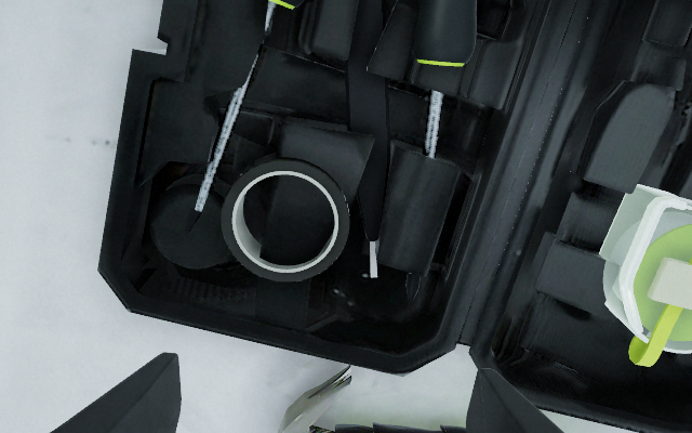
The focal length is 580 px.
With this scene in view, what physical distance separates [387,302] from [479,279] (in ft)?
0.16

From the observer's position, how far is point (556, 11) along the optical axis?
20.9cm

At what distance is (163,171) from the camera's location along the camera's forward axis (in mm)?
250

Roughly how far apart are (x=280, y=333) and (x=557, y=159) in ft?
0.43

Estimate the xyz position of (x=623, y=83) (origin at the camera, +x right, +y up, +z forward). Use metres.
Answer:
(0.111, 0.053, 0.233)

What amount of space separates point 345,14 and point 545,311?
0.16 meters

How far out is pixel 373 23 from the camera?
0.22m

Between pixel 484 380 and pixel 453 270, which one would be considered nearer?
pixel 484 380

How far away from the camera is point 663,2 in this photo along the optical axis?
226mm

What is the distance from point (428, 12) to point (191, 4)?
0.09m

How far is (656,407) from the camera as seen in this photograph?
264 mm

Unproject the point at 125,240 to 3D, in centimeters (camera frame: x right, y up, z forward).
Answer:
(-8.8, -1.0, 23.3)

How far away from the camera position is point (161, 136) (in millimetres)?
225

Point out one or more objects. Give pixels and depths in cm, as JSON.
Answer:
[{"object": "black tape roll", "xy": [237, 235], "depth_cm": 23.1}]

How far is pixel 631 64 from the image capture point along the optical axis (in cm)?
24.0

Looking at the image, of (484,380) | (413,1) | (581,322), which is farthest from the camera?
(581,322)

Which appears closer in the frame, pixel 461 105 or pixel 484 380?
pixel 484 380

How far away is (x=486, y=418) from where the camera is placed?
9.9 centimetres
